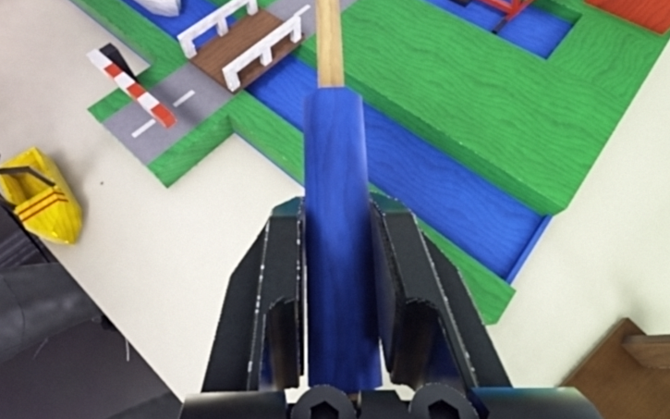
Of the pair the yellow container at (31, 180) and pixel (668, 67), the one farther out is pixel (668, 67).
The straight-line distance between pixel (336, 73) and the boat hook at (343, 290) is 0.07 meters.
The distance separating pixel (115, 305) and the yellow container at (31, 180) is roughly 0.13 meters.
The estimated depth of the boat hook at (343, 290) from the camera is 0.08 meters.
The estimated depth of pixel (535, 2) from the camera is 0.34 meters.
